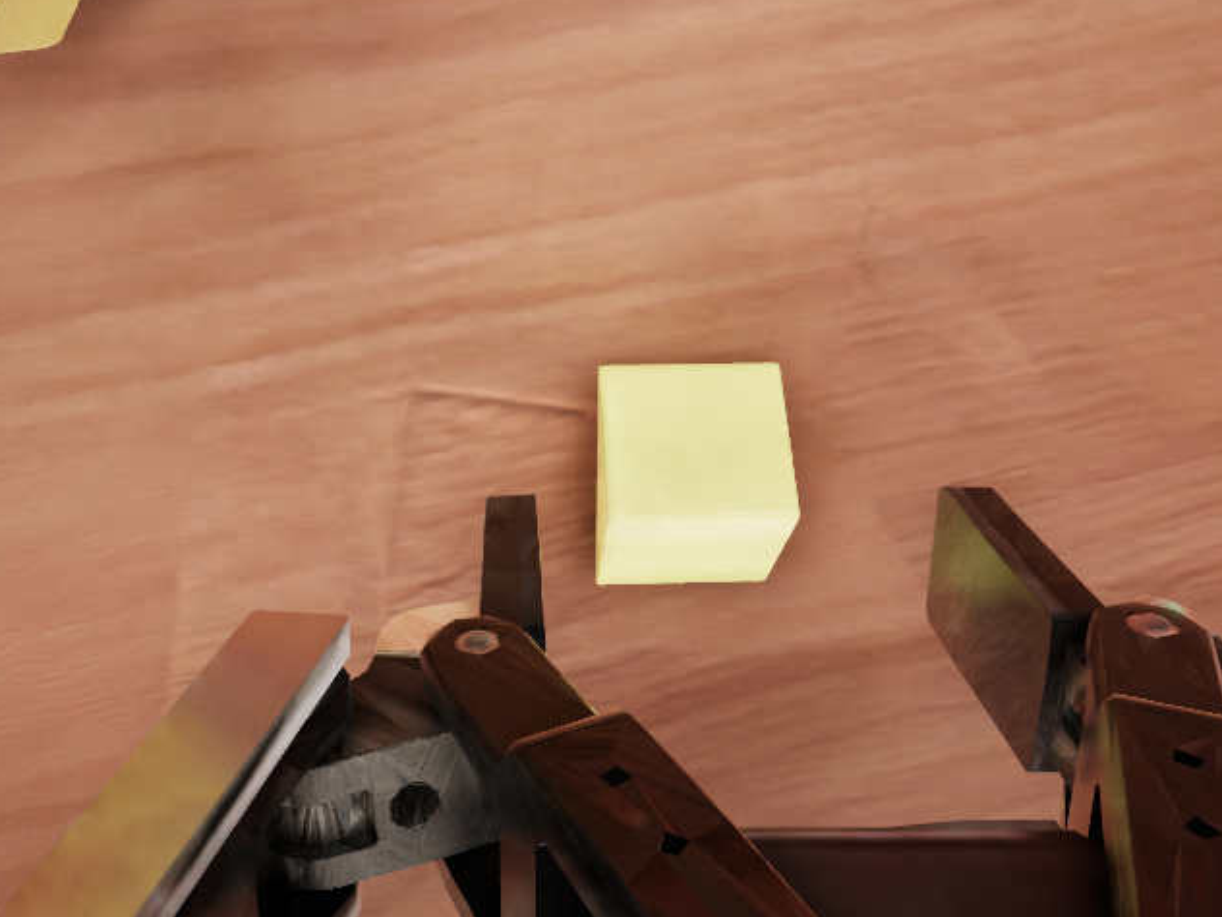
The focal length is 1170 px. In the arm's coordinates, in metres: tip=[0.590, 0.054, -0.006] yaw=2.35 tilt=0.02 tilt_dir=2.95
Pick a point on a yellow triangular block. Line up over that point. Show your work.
Yellow triangular block: pixel (727, 432)
Where the gripper would land: (718, 513)
Gap right in the image ≈ 0.003 m
Gap up in the image ≈ 0.009 m
Image right, in the arm's axes = (cos(yaw), sin(yaw)) = (cos(2.35), sin(2.35)) = (-0.703, 0.711)
Image up, in the arm's axes = (-sin(yaw), cos(yaw)) = (-0.711, -0.703)
Move = gap right · image right + gap up · image up = 0.003 · (-0.703, 0.711) + 0.009 · (-0.711, -0.703) = (-0.009, -0.004) m
Goal = tip + move = (0.590, 0.054) + (-0.009, -0.004) = (0.581, 0.050) m
Length of the move = √((-0.009)² + (-0.004)²) = 0.010 m
Already lined up (within 0.02 m)? 0.010 < 0.02, so yes
